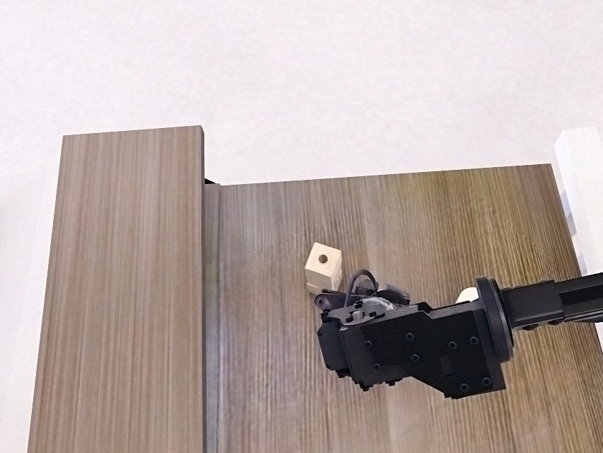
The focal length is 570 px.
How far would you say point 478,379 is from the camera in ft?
1.033

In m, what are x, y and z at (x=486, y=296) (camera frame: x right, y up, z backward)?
(0.101, -0.038, -0.310)

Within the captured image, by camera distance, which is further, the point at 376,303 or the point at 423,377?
the point at 376,303

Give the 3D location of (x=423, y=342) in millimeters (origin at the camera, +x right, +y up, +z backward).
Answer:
(68, -65, -320)

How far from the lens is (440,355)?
1.045 ft

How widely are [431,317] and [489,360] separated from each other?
38mm

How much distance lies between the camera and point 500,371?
314 mm

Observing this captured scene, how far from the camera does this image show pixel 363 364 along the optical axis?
0.330 metres

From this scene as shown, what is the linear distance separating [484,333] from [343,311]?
0.101m

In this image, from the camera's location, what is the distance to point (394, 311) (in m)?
0.347

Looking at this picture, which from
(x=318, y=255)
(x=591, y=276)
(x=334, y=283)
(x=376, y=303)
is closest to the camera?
(x=591, y=276)

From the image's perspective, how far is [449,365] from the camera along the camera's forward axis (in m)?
0.320

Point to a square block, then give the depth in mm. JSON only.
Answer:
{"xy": [322, 266], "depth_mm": 579}

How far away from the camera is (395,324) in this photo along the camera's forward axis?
1.058ft

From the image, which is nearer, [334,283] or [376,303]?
[376,303]

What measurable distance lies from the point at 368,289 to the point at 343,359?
4.03 inches

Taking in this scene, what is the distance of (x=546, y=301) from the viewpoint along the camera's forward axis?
314 mm

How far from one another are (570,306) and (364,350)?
114 millimetres
